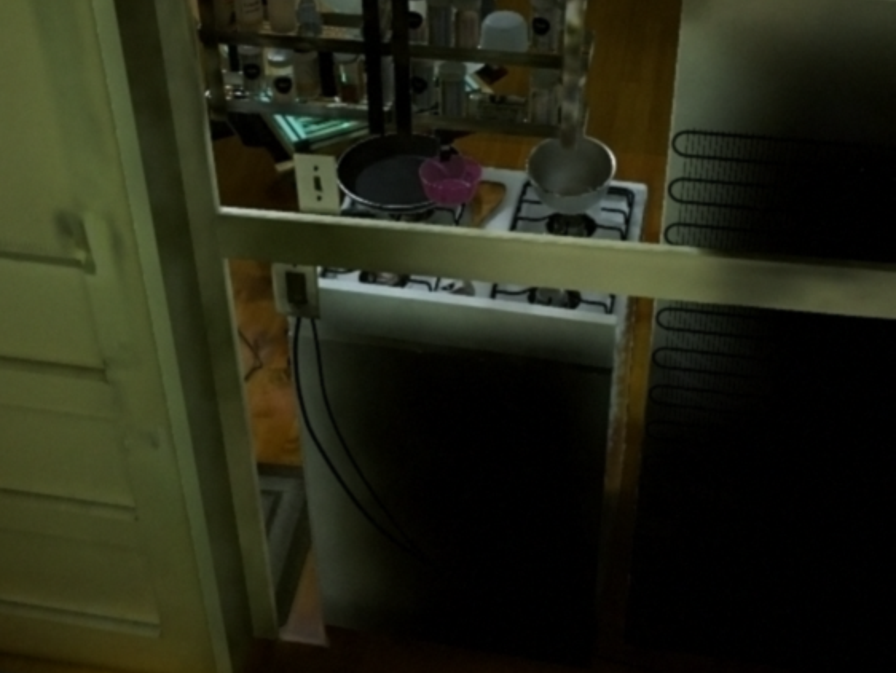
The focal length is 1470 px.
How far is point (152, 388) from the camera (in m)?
2.671
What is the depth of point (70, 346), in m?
2.688
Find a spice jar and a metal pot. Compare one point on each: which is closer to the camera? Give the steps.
Spice jar: pixel (542, 7), depth: about 222.9 cm
Metal pot: pixel (566, 185), depth: about 299.2 cm
Comparison: 222.9 < 299.2
Answer: spice jar
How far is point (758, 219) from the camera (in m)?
2.411
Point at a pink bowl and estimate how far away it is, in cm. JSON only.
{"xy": [451, 190], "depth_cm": 274.4}
